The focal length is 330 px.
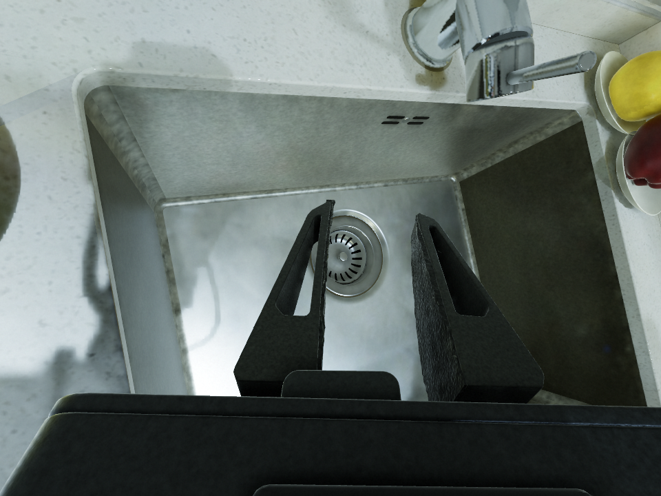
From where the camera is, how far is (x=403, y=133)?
0.34 meters

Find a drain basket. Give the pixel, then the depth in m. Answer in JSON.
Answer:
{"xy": [339, 265], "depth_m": 0.493}

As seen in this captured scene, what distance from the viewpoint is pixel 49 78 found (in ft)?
0.54

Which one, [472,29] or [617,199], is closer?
[472,29]

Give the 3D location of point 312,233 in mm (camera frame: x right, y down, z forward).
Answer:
(-5, -5, 110)

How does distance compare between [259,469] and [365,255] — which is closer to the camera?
[259,469]

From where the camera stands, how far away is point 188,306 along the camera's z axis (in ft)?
1.20

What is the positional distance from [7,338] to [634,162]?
546 mm

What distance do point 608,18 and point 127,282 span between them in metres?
0.54

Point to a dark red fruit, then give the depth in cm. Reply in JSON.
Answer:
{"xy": [655, 163], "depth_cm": 34.9}

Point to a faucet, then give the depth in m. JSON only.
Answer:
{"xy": [496, 60], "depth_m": 0.209}

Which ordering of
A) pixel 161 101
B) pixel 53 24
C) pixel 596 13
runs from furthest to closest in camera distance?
1. pixel 596 13
2. pixel 161 101
3. pixel 53 24

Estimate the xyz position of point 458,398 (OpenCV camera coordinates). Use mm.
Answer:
(26, 30, 65)

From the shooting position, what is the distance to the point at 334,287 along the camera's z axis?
450mm

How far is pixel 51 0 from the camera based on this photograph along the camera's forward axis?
0.550 ft

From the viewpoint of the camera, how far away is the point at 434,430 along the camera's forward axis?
0.147 ft

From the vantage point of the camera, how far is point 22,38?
0.528ft

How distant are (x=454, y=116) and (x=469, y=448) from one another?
349mm

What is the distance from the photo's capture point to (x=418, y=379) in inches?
18.92

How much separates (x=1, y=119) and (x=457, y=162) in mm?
483
